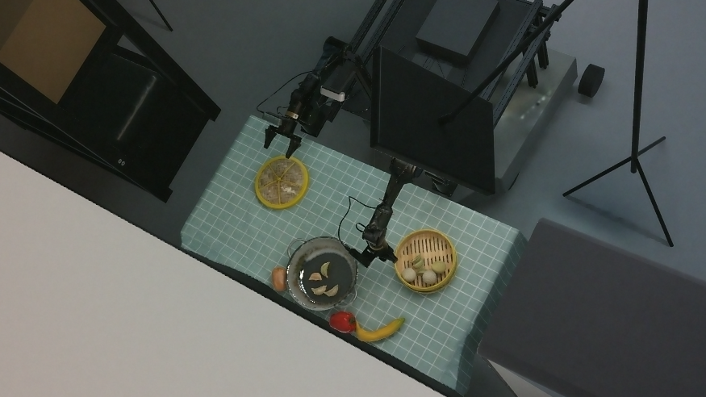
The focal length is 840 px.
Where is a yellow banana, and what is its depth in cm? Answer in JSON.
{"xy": [370, 336], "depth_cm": 292.7}
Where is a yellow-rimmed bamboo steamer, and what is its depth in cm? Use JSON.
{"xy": [445, 240], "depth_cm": 297.2}
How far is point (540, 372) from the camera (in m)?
2.079
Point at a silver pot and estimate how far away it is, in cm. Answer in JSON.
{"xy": [297, 287], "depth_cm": 310.1}
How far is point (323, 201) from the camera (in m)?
3.210
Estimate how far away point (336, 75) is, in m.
2.734
